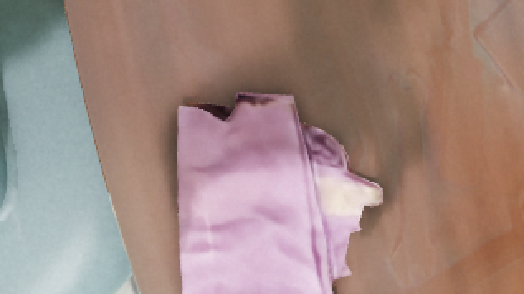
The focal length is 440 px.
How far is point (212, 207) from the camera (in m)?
0.25
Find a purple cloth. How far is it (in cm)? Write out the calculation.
Pixel: (237, 203)
Edges: (178, 220), (359, 220)
Size in pixels = 359 - 178 = 181 px
Physical size ≈ 10.7 cm
Distance from the camera = focal length · physical size / size in pixels = 440 · 10.7 / 181 = 26.0 cm
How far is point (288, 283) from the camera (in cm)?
24.3
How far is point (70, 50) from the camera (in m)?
0.44
